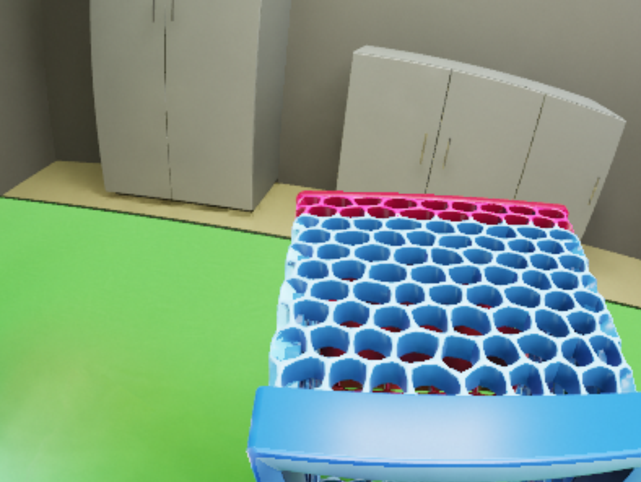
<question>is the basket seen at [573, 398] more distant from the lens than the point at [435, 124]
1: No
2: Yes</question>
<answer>1: No</answer>
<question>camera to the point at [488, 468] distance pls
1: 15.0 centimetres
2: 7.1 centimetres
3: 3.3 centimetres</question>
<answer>2: 7.1 centimetres</answer>
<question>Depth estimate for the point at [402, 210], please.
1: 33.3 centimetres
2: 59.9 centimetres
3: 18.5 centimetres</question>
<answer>3: 18.5 centimetres</answer>
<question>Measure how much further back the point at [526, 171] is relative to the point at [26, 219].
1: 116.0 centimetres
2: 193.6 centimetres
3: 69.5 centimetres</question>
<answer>1: 116.0 centimetres</answer>
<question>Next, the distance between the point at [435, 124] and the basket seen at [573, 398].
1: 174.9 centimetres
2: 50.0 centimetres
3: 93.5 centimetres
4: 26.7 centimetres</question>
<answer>1: 174.9 centimetres</answer>
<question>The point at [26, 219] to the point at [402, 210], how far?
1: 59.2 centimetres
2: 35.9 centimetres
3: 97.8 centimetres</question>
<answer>1: 59.2 centimetres</answer>
